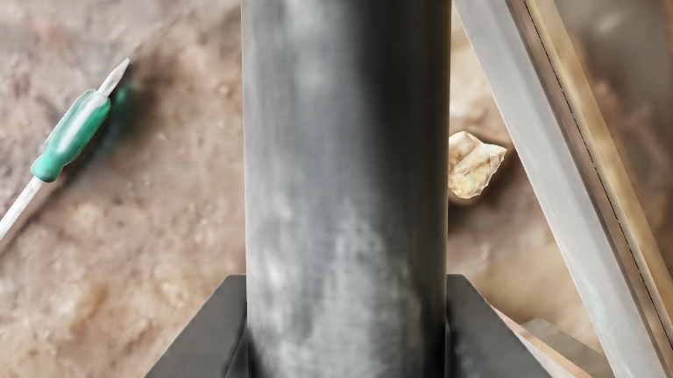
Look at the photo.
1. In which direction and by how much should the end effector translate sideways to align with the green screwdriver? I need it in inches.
Left 6.2 inches
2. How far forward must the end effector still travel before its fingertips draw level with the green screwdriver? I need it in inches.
~9.9 inches
